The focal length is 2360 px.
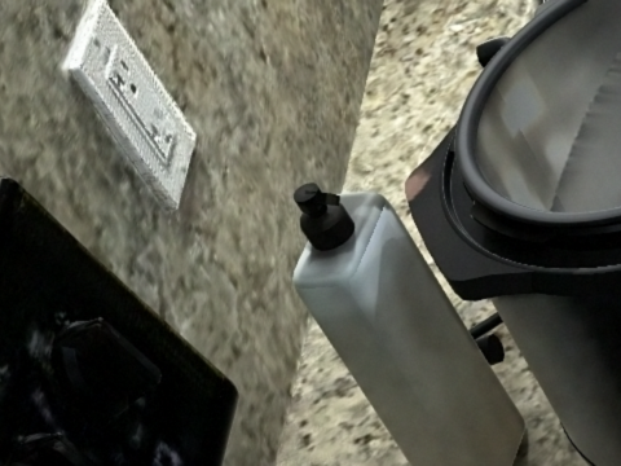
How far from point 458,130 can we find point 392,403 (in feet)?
0.52

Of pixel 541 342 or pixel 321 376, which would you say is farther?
pixel 321 376

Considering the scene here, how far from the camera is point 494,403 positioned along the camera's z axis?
125.5 centimetres

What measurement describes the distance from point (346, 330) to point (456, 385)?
7.9cm

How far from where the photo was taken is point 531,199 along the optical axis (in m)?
1.17

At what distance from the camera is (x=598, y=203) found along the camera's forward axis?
121.5 centimetres

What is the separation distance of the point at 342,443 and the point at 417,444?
0.428 feet

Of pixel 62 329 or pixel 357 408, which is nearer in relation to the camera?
pixel 62 329

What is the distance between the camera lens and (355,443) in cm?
134.4

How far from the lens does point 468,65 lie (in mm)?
1580

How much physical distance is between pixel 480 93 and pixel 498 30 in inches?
18.01

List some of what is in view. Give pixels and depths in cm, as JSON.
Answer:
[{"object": "black block", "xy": [88, 354], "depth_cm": 99.3}, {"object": "soap bottle", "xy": [430, 378], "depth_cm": 120.2}]

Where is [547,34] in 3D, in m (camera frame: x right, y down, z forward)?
(0.117, -0.098, 1.170)

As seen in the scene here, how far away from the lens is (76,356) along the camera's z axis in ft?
3.25

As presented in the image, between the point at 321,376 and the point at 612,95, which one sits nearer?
the point at 612,95

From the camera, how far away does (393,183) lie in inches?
59.82

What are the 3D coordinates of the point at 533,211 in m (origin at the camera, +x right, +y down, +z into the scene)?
(0.099, -0.010, 1.054)

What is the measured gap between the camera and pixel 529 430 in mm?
1282
